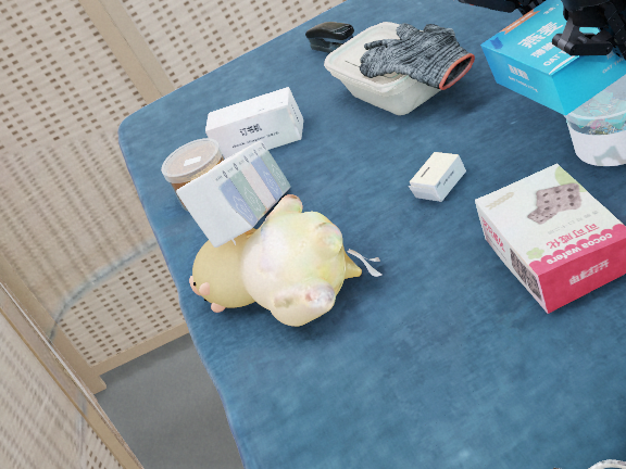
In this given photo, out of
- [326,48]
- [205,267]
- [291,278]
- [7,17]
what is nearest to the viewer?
[291,278]

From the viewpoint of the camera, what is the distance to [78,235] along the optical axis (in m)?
2.116

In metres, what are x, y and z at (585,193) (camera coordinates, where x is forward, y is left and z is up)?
(0.956, -0.274, 0.041)

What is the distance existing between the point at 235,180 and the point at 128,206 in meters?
1.094

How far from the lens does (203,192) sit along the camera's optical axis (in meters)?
1.003

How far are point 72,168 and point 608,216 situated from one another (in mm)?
1372

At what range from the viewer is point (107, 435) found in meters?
1.762

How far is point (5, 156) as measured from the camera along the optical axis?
1.980 meters

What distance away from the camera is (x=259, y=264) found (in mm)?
1001

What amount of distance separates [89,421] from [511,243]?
3.423ft

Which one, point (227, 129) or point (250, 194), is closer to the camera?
point (250, 194)

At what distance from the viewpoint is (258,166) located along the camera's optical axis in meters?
1.169

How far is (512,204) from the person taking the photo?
3.218ft

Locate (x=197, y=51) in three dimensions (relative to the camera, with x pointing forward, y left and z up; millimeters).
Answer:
(1979, 240, 380)

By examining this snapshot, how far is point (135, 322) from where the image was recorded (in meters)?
2.276

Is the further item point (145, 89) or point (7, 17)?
point (145, 89)

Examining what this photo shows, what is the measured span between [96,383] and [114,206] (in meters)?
0.495
